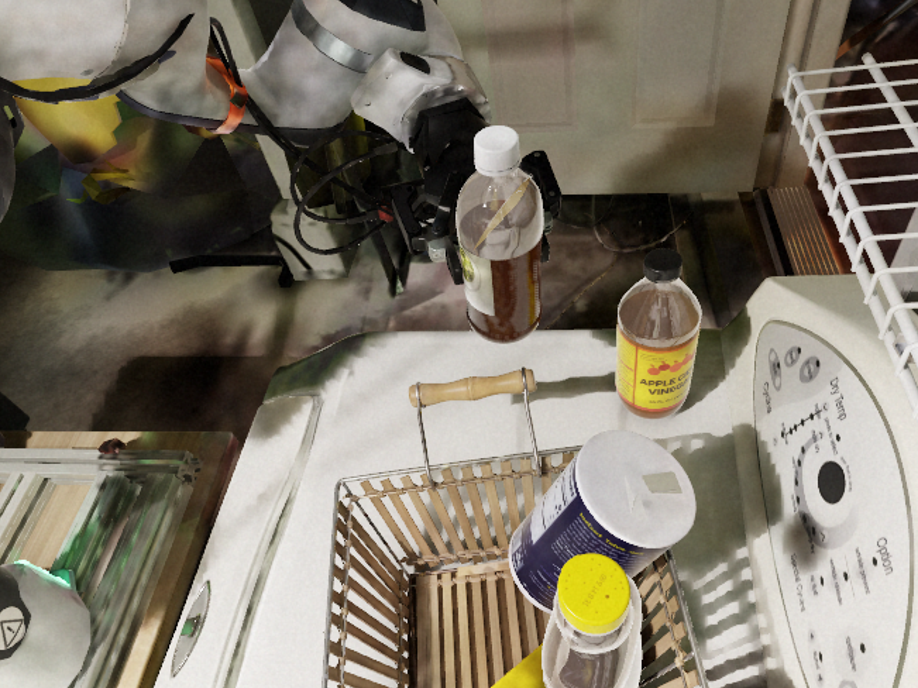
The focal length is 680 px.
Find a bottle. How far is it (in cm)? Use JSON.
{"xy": [505, 213], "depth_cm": 47.0}
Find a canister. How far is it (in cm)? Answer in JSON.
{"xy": [631, 496], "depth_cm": 44.0}
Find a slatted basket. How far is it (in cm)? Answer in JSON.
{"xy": [453, 678], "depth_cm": 54.1}
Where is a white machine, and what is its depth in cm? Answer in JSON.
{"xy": [260, 494], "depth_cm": 73.6}
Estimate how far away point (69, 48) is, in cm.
39.5
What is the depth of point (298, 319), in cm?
216.3
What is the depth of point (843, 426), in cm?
50.6
